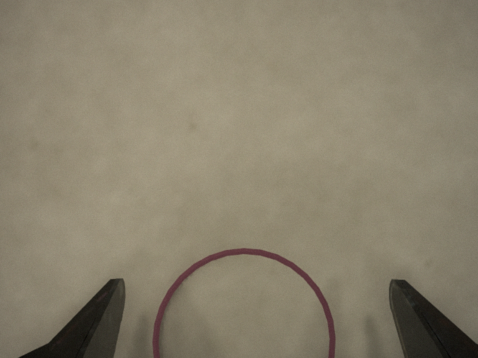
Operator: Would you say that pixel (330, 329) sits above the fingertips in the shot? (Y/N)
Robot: N.
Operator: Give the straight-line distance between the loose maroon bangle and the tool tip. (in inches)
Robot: Close to 1.4 inches.
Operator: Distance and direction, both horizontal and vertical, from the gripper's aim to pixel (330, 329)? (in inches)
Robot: Shift it 0.9 inches to the right and 1.2 inches down.
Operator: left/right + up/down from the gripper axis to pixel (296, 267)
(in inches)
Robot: The alignment correction needed for pixel (296, 267) in the gripper's own frame is 0.5 inches to the right and 0.6 inches down.
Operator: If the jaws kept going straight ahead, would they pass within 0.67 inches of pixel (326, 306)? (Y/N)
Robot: N
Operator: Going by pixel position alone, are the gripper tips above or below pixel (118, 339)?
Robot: The gripper tips appear above pixel (118, 339) in the image.
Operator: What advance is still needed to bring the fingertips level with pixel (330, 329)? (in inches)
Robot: 0.6 inches forward.
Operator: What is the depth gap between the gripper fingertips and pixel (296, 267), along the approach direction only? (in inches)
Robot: 1.0 inches from the fingertips.
